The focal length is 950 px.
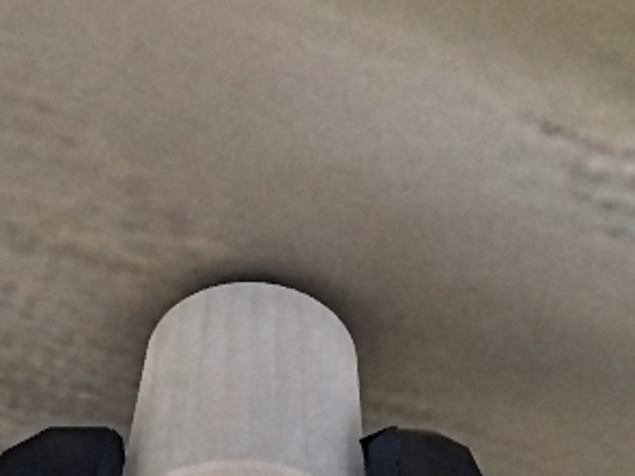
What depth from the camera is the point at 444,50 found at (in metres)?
0.11

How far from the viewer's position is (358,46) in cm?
10.8

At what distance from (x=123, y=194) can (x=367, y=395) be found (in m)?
0.05

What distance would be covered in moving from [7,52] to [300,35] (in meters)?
0.03

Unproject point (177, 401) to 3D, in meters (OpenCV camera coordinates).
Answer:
(-0.016, 0.018, 0.109)

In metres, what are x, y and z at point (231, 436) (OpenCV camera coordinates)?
(-0.009, 0.021, 0.103)

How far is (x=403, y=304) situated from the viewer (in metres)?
0.13

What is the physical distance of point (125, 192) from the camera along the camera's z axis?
12.0 cm

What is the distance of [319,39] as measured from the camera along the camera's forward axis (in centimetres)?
10.8

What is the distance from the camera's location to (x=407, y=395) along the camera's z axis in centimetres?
14.2

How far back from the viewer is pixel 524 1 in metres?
0.10

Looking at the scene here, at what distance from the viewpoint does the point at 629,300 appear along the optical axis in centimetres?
13.2

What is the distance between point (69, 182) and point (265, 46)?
0.03 metres

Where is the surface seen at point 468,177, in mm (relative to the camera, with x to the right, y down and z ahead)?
(19, -8, 119)

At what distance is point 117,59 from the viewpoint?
10.9cm
